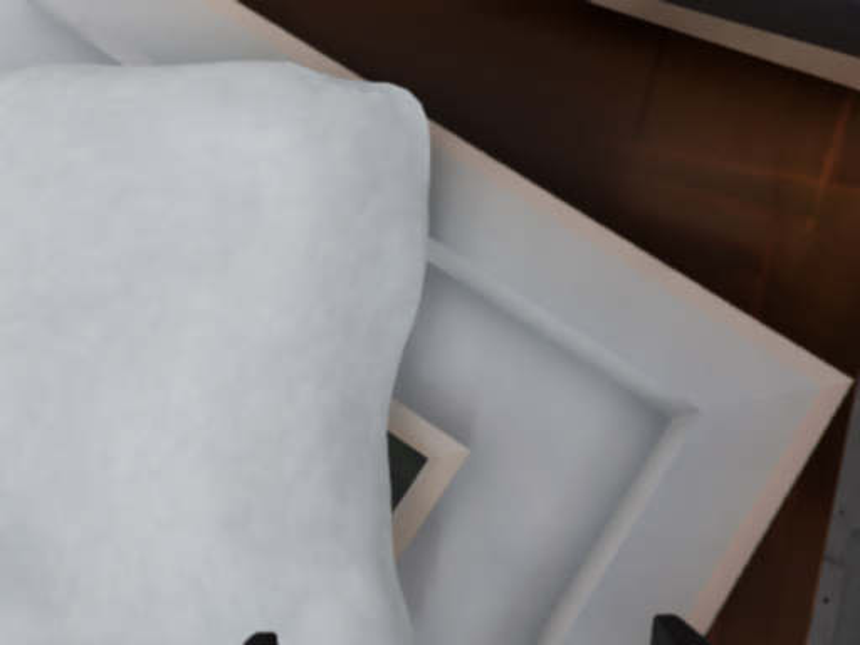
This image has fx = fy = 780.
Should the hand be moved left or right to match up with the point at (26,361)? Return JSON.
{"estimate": "left"}
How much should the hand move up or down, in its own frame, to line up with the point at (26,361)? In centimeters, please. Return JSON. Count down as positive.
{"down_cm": -2.3}
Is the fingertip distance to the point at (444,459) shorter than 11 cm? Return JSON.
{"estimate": true}
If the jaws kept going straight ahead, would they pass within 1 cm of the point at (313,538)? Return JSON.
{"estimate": false}
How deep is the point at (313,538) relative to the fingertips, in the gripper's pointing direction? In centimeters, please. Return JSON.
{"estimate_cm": 2.9}
